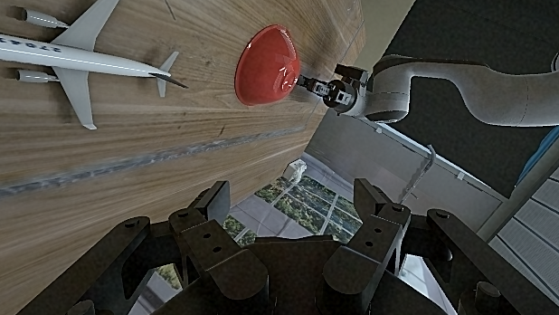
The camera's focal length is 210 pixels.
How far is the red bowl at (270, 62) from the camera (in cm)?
36.5
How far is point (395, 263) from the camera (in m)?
0.081
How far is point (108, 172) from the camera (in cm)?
25.4
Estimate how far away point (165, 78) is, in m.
0.216
